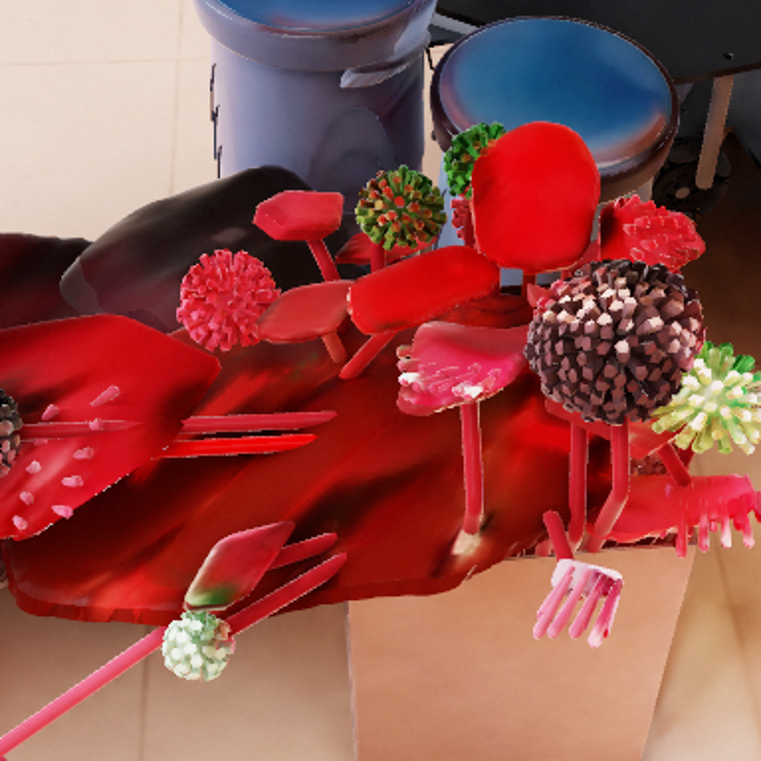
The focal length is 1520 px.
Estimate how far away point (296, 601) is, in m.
1.128
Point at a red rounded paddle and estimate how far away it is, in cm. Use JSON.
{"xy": [466, 276], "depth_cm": 122.7}
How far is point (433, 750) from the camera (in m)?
1.394
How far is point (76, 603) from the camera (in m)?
1.194
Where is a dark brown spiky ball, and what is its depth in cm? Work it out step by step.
Location: (619, 343)
Edge pixels: (525, 358), (650, 420)
Size in the image = √((650 − 525)² + (420 − 358)²) = 140 px
Physical size ≈ 9.8 cm
Depth = focal length × physical size ÷ size in the image = 1520 × 9.8 ÷ 140 = 106.4 cm
